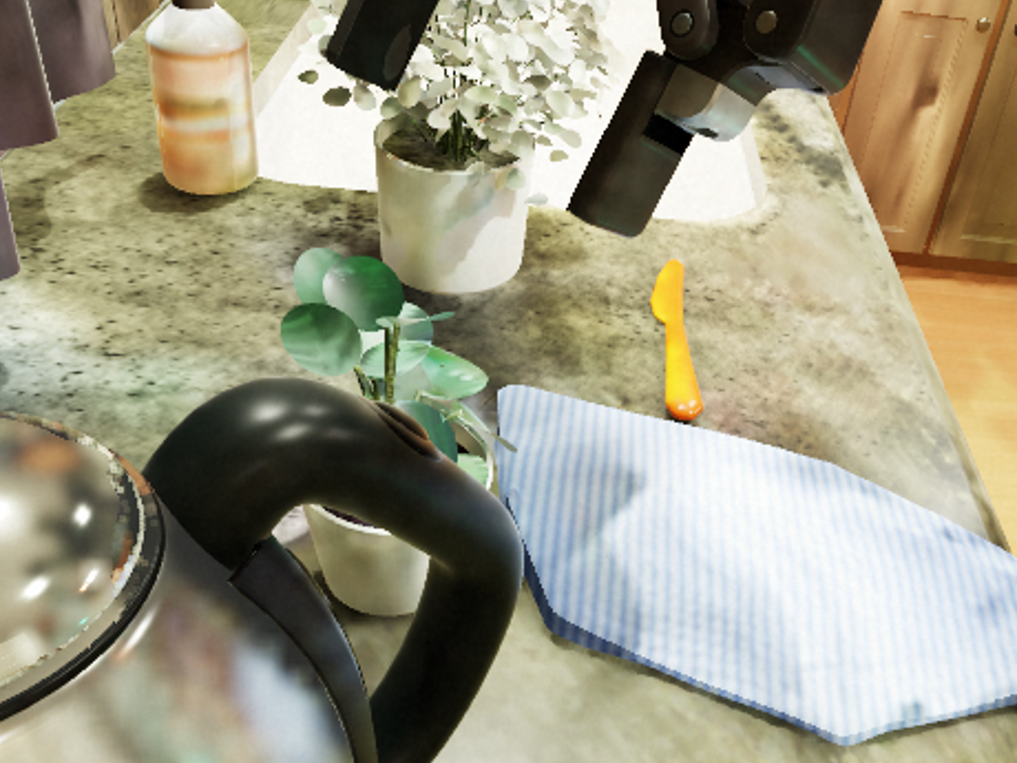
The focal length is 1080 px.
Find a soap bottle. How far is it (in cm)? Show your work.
Pixel: (193, 144)
Edges: (194, 11), (211, 194)
Span in the image = √((211 - 194)² + (194 - 11)²) = 184 px
Actual span ≈ 12.3 cm
Distance = focal length · actual span / span in the image = 1080 · 12.3 / 184 = 72.2 cm
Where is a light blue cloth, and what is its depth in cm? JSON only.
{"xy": [766, 534], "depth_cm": 52.1}
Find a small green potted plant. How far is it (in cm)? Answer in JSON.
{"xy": [394, 348], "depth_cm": 40.1}
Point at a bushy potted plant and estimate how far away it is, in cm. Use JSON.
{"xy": [436, 189], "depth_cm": 63.5}
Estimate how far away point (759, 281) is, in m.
0.750
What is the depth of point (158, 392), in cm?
57.7
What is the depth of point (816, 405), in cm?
64.4
